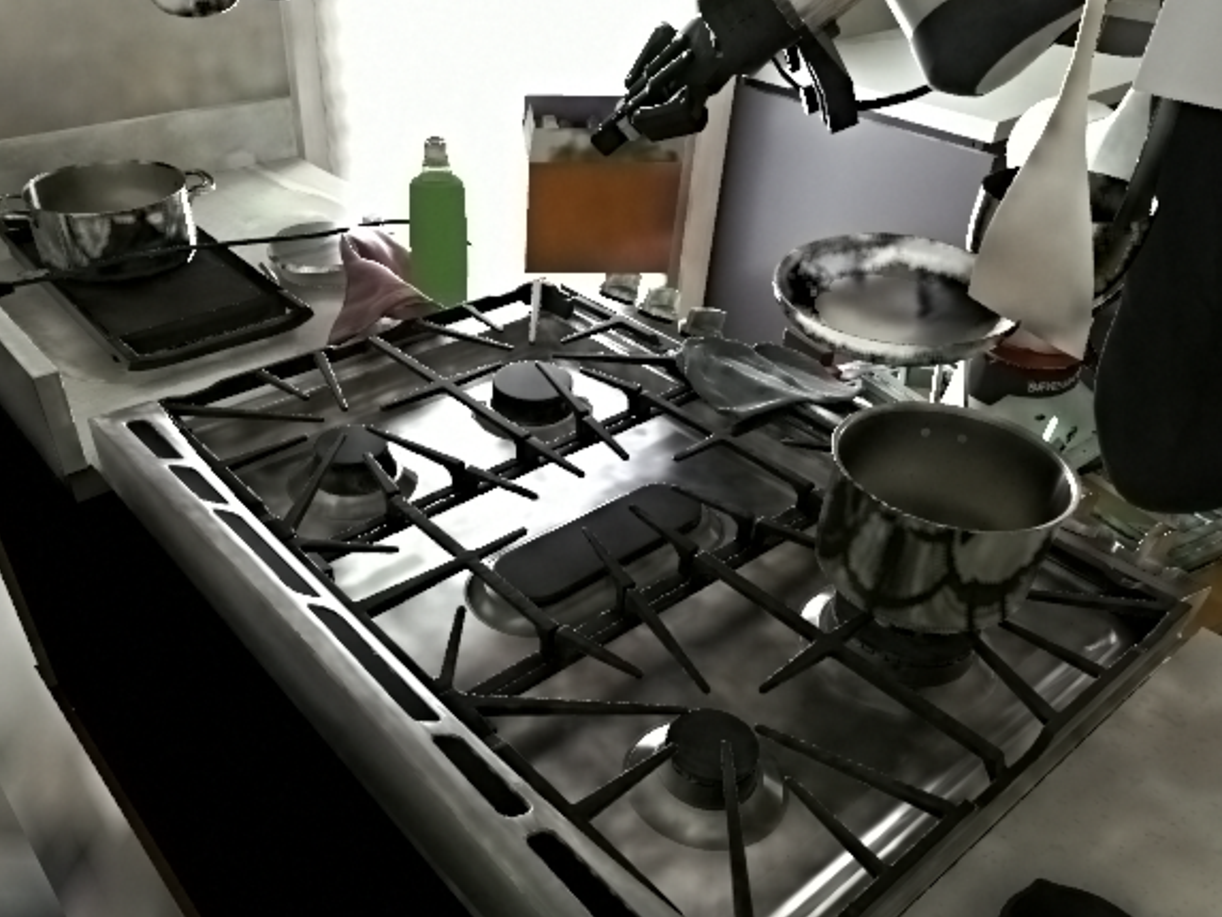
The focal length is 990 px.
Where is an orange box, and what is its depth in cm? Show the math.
Pixel: (602, 210)
Edges: (520, 183), (680, 188)
Span in pixels = √((680 − 520)² + (188 − 183)²) = 160 px
Actual span ≈ 14.2 cm
Depth = focal length × actual span / span in pixels = 990 × 14.2 / 160 = 87.9 cm
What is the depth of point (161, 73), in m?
1.510
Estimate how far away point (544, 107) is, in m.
0.905
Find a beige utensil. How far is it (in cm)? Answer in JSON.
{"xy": [1033, 265], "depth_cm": 28.1}
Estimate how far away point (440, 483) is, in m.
0.993
